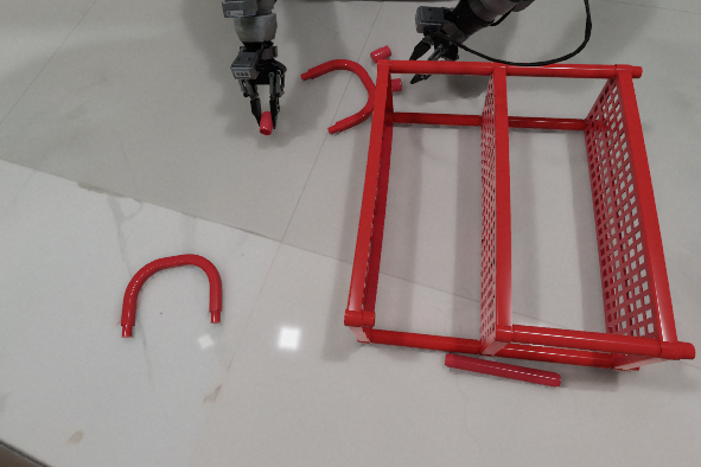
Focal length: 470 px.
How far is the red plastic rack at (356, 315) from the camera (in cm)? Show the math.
Real size ≈ 40.8 cm
Edges: (360, 212), (658, 218)
Size in pixels = √((658 − 360)² + (218 − 212)²) = 298 px
Depth = focal length × real size ÷ size in pixels = 470 × 40.8 ÷ 298 = 64.3 cm
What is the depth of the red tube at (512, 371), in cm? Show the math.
Real size ≈ 17.2 cm
Edges: (444, 359), (560, 380)
Size in pixels = √((560 − 444)² + (380 − 359)²) = 118 px
Depth = focal length × real size ÷ size in pixels = 470 × 17.2 ÷ 118 = 68.5 cm
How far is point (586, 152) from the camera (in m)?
0.880
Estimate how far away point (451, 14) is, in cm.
81.7
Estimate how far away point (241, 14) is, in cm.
74.6
